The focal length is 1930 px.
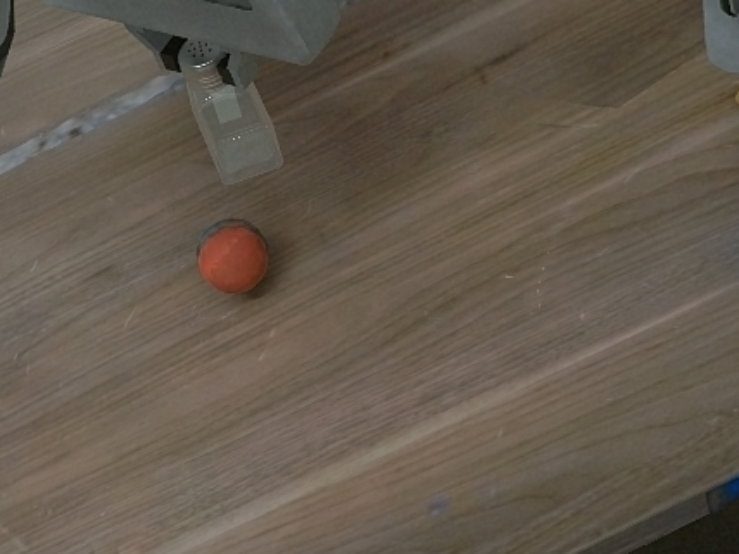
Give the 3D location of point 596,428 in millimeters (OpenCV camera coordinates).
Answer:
(123, 83, 1054)

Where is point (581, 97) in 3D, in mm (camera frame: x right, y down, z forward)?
(132, -113, 1209)

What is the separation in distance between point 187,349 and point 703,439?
1.042 ft

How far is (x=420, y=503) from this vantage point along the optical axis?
1052 millimetres

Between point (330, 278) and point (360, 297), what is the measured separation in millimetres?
26

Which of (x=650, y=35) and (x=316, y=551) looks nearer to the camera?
(x=316, y=551)

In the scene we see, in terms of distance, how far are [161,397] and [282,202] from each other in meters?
0.16

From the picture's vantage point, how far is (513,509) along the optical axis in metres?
1.03

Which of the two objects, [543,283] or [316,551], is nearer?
[316,551]

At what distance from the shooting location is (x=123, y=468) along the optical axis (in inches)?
43.96

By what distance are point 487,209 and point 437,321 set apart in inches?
3.40

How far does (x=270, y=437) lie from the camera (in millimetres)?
1104

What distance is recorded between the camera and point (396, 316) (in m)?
1.14

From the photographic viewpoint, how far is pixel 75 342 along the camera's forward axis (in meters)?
1.19

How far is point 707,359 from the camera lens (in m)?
1.06

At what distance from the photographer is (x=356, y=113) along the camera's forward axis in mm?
1250

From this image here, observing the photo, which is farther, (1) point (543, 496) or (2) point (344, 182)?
(2) point (344, 182)
